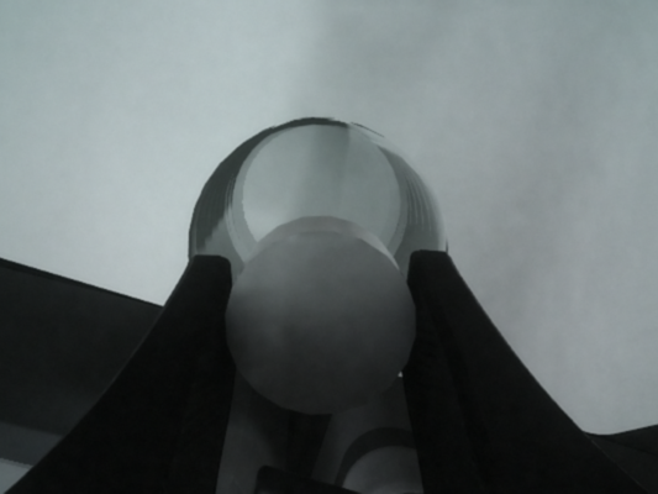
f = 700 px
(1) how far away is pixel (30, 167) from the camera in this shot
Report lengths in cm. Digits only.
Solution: 36.0
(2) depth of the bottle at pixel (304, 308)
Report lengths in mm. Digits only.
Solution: 108
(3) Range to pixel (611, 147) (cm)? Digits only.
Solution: 36.7
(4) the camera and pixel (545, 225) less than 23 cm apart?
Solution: No.
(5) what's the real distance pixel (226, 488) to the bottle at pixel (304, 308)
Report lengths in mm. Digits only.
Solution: 558
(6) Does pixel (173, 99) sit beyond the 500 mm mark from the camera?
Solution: No.
